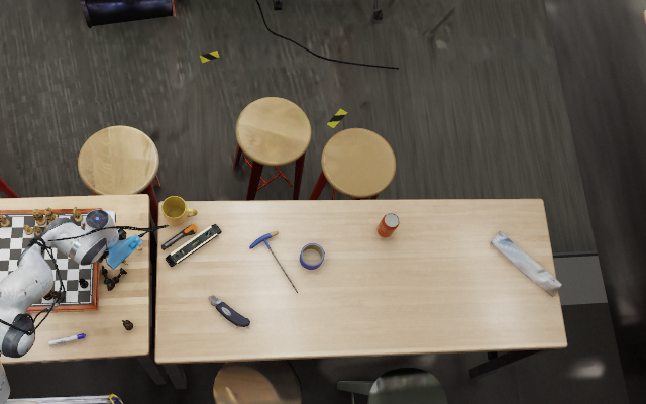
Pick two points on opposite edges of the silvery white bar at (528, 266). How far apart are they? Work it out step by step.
True span ≈ 31.1 cm
Edge pixels: (494, 237), (557, 291)
Apparent span = sqrt((557 - 494)^2 + (291 - 237)^2) = 83 px
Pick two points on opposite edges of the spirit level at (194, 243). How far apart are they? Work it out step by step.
True span ≈ 22.6 cm
Edge pixels: (167, 263), (218, 227)
Apparent span = sqrt((218 - 167)^2 + (263 - 227)^2) = 62 px
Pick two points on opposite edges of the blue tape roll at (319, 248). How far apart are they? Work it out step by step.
True span ≈ 9.9 cm
Edge pixels: (305, 268), (317, 244)
Apparent span = sqrt((317 - 305)^2 + (268 - 244)^2) = 27 px
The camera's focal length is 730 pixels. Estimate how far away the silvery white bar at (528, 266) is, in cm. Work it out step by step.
Distance = focal length * true span / apparent span = 730 * 31.1 / 83 = 273.5 cm
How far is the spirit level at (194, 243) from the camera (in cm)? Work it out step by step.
Distance = focal length * true span / apparent span = 730 * 22.6 / 62 = 266.1 cm
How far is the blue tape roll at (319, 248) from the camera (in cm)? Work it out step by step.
Distance = focal length * true span / apparent span = 730 * 9.9 / 27 = 267.7 cm
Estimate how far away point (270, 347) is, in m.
2.584
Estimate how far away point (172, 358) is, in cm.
252.9
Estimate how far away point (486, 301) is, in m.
2.748
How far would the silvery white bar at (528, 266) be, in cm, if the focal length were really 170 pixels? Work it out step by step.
Distance = focal length * true span / apparent span = 170 * 31.1 / 83 = 63.7 cm
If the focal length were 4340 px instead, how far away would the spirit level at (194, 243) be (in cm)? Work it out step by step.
Distance = focal length * true span / apparent span = 4340 * 22.6 / 62 = 1582.0 cm
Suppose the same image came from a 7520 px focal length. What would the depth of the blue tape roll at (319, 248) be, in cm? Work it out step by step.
Distance = focal length * true span / apparent span = 7520 * 9.9 / 27 = 2757.3 cm
